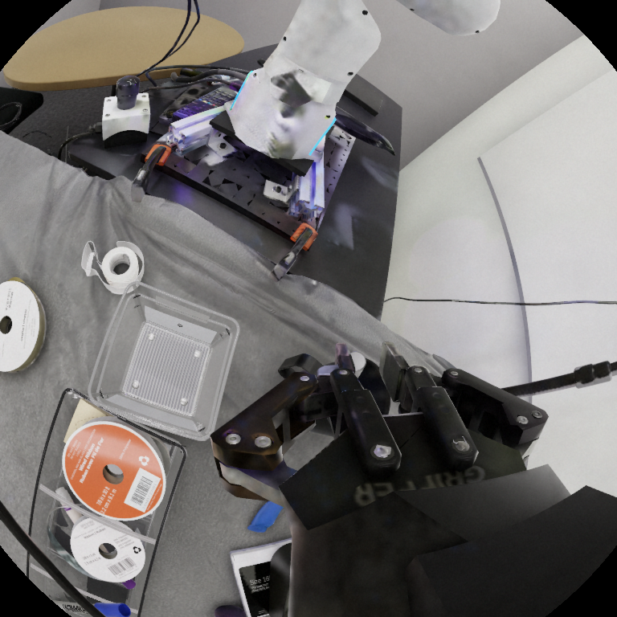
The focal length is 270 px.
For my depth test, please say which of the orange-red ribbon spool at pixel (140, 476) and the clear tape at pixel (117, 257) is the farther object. The clear tape.
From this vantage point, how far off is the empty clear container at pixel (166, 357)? 23.8cm.
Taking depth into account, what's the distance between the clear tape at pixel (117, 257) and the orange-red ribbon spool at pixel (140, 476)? 23.1cm.
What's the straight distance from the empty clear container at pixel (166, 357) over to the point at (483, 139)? 162.0cm.
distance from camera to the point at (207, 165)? 34.0cm.
